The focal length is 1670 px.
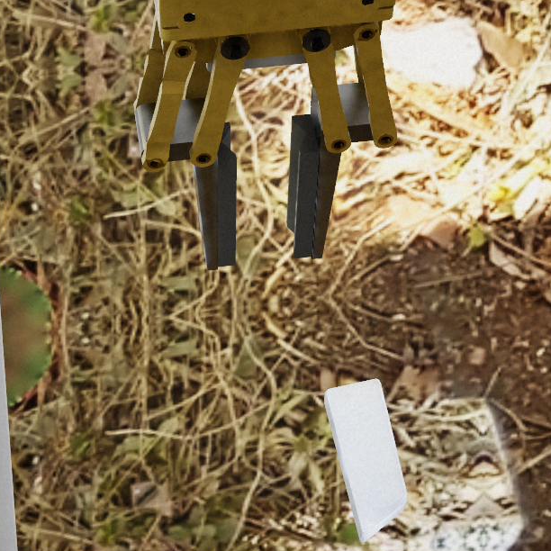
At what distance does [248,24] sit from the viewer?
0.57 meters

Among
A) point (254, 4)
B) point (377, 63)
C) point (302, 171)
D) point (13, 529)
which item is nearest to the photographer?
point (254, 4)

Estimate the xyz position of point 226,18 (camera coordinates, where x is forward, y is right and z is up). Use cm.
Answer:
(56.9, -1.7, 8.8)

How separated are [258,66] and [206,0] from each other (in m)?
0.05

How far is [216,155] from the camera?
632 millimetres

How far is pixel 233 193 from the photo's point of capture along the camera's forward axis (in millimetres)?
660

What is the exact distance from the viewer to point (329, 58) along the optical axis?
1.968 feet

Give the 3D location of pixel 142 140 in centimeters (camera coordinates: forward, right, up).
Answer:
(63.2, -5.0, 5.1)

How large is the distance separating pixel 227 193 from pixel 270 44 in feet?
0.27

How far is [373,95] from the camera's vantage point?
2.032ft

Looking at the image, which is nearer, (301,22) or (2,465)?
(301,22)

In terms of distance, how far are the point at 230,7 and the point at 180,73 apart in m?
0.04

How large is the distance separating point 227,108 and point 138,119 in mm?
45

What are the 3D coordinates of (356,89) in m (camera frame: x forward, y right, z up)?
(0.649, 0.031, 0.072)

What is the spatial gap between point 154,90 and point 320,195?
8.1 centimetres

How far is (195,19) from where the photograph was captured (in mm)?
567

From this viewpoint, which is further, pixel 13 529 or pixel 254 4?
pixel 13 529

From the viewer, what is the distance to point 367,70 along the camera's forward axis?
608mm

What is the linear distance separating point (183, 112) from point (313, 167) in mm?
57

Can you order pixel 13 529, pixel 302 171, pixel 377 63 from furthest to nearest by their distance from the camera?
pixel 13 529 → pixel 302 171 → pixel 377 63

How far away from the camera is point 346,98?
64.6 centimetres

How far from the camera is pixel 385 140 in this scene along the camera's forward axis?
25.31 inches

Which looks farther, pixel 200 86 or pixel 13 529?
pixel 13 529
